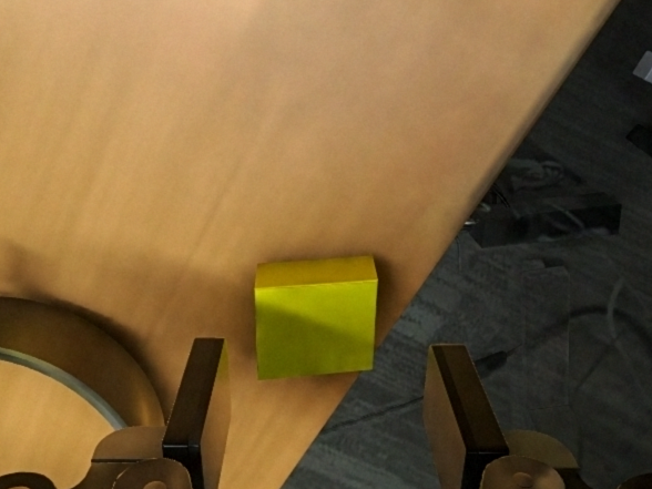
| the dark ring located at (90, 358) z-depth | 0.169 metres |
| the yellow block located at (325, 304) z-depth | 0.165 metres |
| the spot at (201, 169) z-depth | 0.165 metres |
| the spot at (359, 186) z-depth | 0.169 metres |
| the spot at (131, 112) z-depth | 0.159 metres |
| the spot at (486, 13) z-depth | 0.153 metres |
